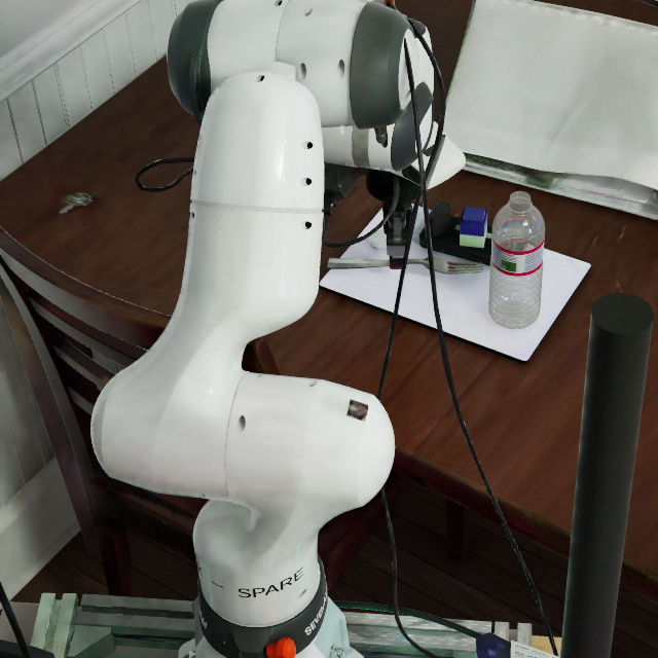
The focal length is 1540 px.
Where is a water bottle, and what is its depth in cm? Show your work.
Location: (512, 281)
Opposite edges: (491, 258), (542, 261)
Size in pixels = √((542 - 491)² + (261 - 258)²) = 51 px
True size ≈ 6.2 cm
Distance = focal length · true size / size in pixels = 1540 · 6.2 / 51 = 187.2 cm
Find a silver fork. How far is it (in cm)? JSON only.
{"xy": [348, 264], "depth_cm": 197.4}
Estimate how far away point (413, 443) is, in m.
1.81
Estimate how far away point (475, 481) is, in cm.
176.4
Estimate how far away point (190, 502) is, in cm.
216.8
